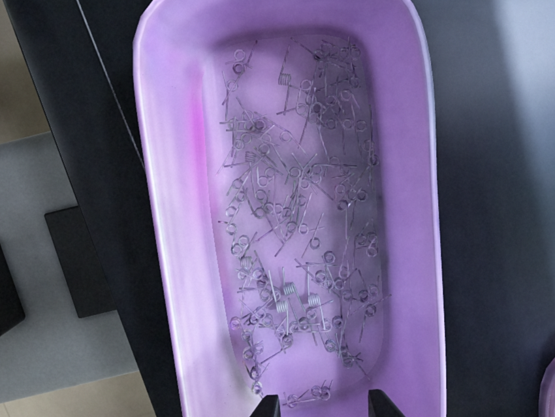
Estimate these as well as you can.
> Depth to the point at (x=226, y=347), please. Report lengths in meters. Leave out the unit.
0.180
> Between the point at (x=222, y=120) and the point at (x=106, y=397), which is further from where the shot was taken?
point at (x=106, y=397)
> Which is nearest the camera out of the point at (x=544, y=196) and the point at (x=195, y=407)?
point at (x=195, y=407)
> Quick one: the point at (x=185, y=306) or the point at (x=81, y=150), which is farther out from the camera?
point at (x=81, y=150)
